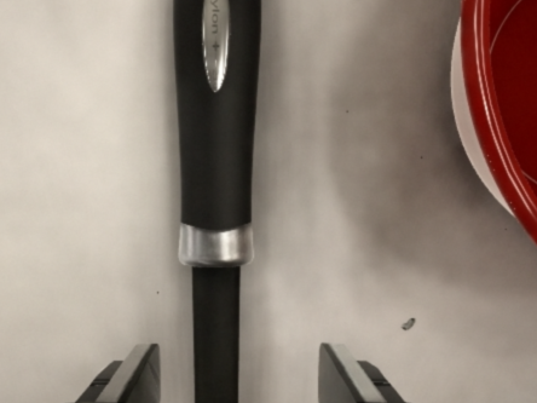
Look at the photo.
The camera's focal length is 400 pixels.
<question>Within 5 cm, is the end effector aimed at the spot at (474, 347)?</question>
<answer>no</answer>
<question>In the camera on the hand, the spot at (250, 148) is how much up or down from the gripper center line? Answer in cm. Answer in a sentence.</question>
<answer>Moving 6.9 cm up aligns it.</answer>
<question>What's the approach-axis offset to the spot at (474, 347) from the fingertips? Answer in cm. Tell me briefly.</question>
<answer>3.3 cm forward.</answer>
